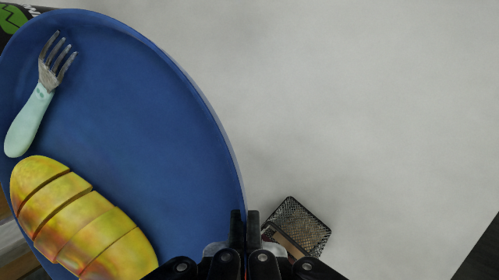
> For the fingers to point straight at the fork @ (17, 142), how much horizontal and vertical travel is needed? Reply in plain English.
Move 186 mm to the left and 20 mm up to align with the fork @ (17, 142).
> For the fingers to point straight at the yellow toy bread @ (82, 241), how much horizontal and vertical travel is needed? Reply in plain English.
Move 112 mm to the left and 31 mm down to align with the yellow toy bread @ (82, 241).
> Looking down the gripper's axis, how far ahead of the tips is the fork @ (17, 142)? Reply in plain English.
86 mm forward.
> How far must the jaws travel forward to reach the level of the yellow toy bread @ (82, 241)? Reply in plain English.
25 mm ahead.
